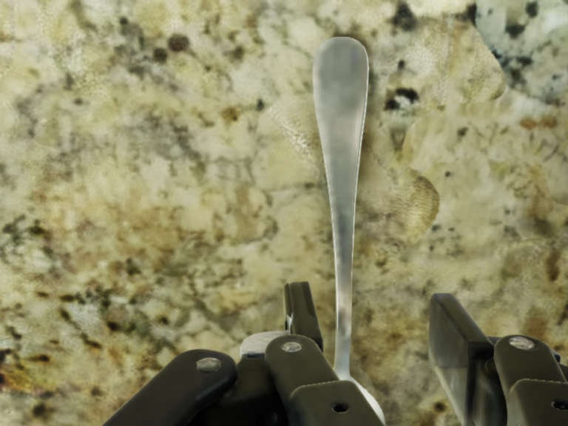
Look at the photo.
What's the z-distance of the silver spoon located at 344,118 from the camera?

Roughly 0.212 meters from the viewpoint.

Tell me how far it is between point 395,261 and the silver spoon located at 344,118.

Around 0.062 meters, point to point.

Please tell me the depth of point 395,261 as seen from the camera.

About 0.233 meters from the camera.

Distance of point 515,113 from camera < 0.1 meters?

No

